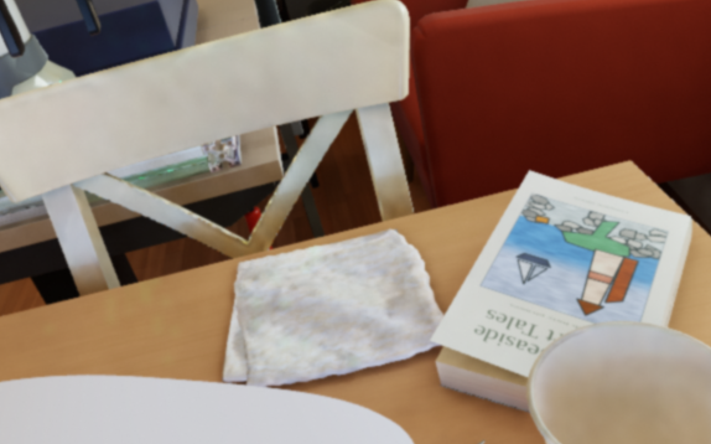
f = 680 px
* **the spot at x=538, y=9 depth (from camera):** 116.2 cm
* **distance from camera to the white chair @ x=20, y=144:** 62.7 cm
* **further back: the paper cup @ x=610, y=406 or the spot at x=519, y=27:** the spot at x=519, y=27
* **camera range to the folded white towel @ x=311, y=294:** 56.1 cm
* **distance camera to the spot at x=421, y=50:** 118.1 cm
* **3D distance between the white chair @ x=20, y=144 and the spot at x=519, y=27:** 85.1 cm
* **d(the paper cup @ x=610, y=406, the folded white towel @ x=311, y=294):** 26.3 cm
